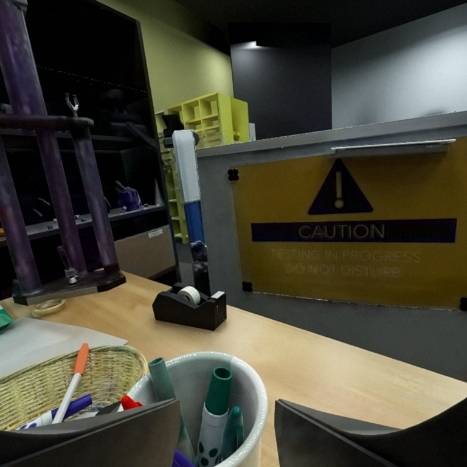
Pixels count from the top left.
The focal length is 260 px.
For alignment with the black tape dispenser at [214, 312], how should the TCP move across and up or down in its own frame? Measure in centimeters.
left: 3.8 / down: 15.7
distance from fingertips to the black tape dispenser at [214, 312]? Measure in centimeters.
36.7
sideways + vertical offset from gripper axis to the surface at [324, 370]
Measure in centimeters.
right: 11.9 / down: 17.9
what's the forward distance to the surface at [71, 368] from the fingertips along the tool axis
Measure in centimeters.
20.6
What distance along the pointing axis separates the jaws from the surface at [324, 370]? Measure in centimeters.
22.1
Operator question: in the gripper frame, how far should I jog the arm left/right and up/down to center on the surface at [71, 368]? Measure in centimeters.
left: 21.0 / down: 16.2
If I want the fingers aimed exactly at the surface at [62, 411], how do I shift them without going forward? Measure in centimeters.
left: 17.9 / down: 16.1
